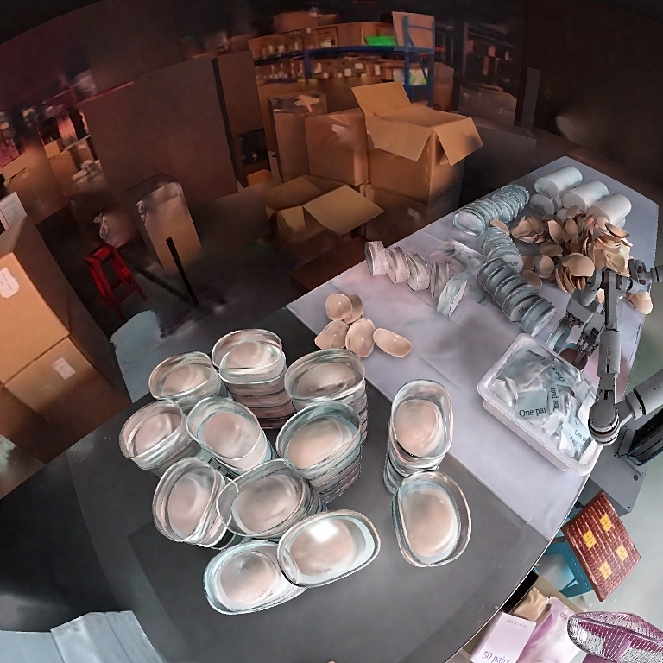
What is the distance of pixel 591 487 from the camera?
971mm

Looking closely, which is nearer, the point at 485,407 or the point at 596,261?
the point at 485,407

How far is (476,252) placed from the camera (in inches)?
54.38

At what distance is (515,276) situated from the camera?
110.0 centimetres

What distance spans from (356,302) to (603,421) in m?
0.875

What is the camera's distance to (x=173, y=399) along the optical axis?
663 millimetres

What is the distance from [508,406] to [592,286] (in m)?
0.381

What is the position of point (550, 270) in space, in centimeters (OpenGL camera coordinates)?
(94.4, 26.3, -119.1)

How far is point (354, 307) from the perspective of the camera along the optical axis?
1176 mm

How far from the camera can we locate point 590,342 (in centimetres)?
83.4

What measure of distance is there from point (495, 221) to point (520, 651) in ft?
5.727

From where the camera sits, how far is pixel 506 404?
2.515ft

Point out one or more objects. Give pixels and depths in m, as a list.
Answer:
- reddish-brown square seat (609,548): 0.687 m

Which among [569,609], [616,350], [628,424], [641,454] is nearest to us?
[616,350]

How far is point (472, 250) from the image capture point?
138.1 cm

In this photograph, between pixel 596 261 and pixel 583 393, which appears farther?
pixel 596 261

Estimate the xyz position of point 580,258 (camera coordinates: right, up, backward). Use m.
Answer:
(1.095, 0.321, -1.138)

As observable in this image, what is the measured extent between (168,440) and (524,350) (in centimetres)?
98.2
